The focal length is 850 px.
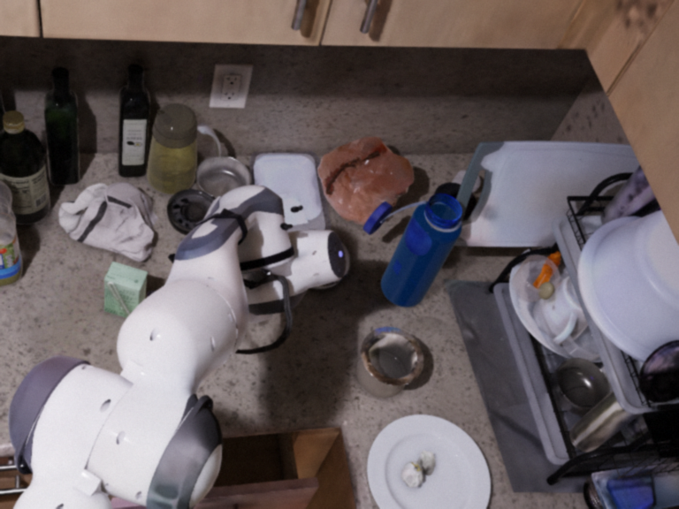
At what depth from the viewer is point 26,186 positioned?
1478mm

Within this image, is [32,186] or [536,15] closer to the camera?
[536,15]

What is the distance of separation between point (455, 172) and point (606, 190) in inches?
15.89

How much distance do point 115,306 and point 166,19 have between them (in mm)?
595

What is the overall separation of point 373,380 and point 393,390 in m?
0.044

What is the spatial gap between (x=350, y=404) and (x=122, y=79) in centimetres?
72.3

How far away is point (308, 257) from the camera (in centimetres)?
119.5

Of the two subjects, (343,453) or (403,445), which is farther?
(343,453)

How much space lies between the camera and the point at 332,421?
4.920ft

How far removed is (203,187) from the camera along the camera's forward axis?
171.6 centimetres

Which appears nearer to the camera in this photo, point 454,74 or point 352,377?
point 352,377

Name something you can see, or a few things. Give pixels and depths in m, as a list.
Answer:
- green box (118,301): 1.474 m
- white towel (120,221): 1.568 m

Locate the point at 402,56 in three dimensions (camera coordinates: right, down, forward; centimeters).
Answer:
(12.1, -37.9, 162.7)

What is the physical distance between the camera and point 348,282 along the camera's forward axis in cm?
166.8

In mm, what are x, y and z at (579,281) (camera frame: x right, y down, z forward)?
(385, 43, 1359)

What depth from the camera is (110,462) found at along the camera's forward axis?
80.1 cm

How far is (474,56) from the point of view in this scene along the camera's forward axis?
166.8 cm

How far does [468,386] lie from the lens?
5.239 ft
